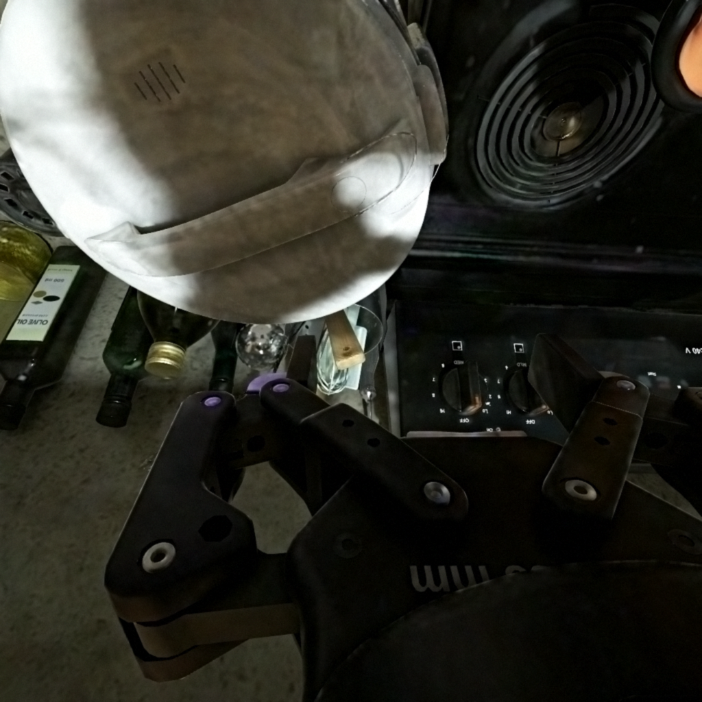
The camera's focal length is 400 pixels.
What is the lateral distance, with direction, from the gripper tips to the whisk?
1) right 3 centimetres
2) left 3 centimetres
2) left 3 centimetres
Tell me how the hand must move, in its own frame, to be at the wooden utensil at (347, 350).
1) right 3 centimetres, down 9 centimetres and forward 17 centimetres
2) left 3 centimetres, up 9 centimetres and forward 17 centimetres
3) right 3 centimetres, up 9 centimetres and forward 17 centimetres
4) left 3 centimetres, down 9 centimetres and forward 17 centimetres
4) left 3 centimetres, down 9 centimetres and forward 17 centimetres
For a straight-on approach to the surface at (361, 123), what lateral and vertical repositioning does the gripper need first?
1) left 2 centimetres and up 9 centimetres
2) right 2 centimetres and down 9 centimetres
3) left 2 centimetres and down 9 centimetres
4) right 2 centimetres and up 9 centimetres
1) left 2 centimetres and up 9 centimetres
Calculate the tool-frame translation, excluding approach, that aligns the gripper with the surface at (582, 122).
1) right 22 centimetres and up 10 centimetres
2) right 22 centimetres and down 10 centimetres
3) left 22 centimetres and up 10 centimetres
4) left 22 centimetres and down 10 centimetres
1) right 22 centimetres and up 10 centimetres
